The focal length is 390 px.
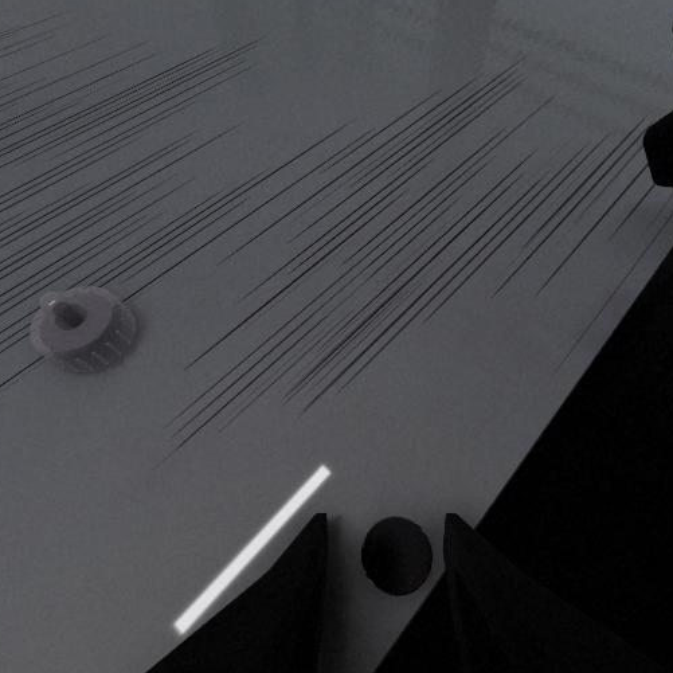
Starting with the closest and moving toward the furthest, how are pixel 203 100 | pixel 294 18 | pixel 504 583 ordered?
pixel 504 583, pixel 203 100, pixel 294 18

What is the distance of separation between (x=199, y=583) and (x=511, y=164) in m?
0.214

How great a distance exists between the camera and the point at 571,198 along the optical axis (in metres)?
0.177

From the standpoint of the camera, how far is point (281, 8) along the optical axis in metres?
0.285

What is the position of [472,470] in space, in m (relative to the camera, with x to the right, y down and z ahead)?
(0.044, 0.043, 0.119)

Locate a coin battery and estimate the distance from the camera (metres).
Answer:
[398,551], 0.106 metres

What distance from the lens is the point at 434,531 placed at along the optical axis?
111 mm

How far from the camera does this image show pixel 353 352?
14.4 cm

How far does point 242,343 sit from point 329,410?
43 mm

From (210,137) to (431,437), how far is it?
7.44 inches

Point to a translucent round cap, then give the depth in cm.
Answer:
[83,344], 13.8 cm

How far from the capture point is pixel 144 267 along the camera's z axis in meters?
0.171

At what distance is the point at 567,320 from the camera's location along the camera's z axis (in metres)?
0.144

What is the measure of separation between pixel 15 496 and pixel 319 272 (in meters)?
0.125

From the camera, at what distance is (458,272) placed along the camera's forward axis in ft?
0.522

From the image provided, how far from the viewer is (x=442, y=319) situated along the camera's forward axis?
0.148 meters

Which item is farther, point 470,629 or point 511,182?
point 511,182

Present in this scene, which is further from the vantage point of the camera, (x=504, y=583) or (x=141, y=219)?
(x=141, y=219)

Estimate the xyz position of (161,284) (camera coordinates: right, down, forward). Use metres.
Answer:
(-0.070, -0.021, 0.166)
